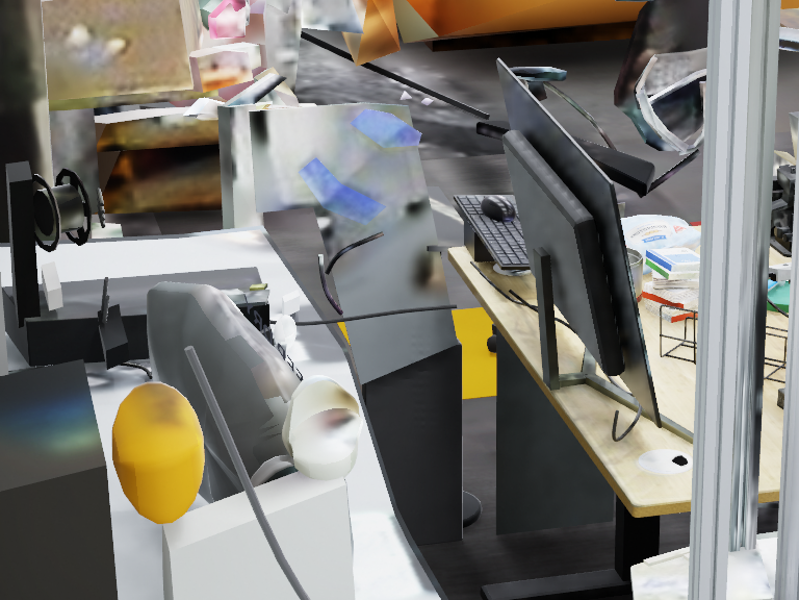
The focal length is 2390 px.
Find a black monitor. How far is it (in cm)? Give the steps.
Location: (558, 189)
Endpoints: (510, 70), (616, 400)
Apparent size = sqrt((616 - 510)^2 + (400 - 70)^2) = 347 px
True size ≈ 61.3 cm
Distance from the camera = focal length * true size / apparent size = 2390 * 61.3 / 347 = 422.2 cm
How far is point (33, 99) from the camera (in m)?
5.070
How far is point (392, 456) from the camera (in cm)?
515.0
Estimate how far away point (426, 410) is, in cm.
513.3
